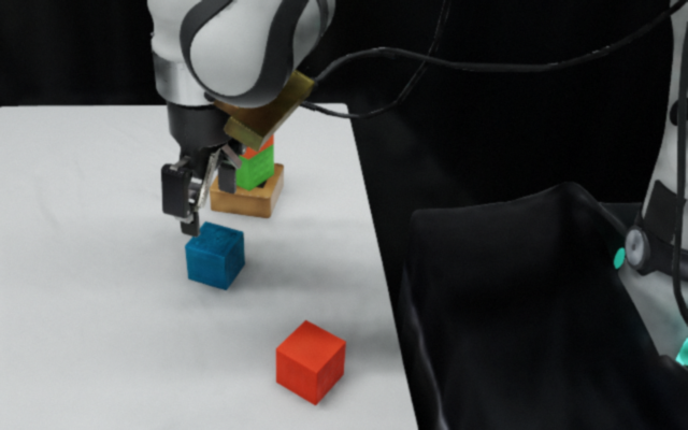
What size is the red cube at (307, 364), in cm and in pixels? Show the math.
Actual span ~ 7.3 cm
Edges: (292, 391), (327, 332)
Span in the image = sqrt((327 - 292)**2 + (391 - 332)**2) = 69 px
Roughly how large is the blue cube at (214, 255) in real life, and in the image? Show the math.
Actual span ~ 7.6 cm
Edges: (206, 284), (223, 225)
Span in the image = sqrt((223 - 206)**2 + (284 - 225)**2) = 61 px
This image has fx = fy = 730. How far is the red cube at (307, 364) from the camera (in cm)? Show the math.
Depth = focal length * actual span / span in the image = 730 * 7.3 / 69 = 77.2 cm
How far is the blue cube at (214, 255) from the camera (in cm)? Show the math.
Depth = focal length * actual span / span in the image = 730 * 7.6 / 61 = 91.0 cm
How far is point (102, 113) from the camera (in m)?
1.23
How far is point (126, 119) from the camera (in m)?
1.22
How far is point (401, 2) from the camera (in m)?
1.39
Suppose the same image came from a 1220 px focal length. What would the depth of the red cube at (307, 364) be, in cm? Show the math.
Depth = focal length * actual span / span in the image = 1220 * 7.3 / 69 = 129.1 cm
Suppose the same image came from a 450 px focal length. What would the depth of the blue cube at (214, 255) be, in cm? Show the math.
Depth = focal length * actual span / span in the image = 450 * 7.6 / 61 = 56.1 cm
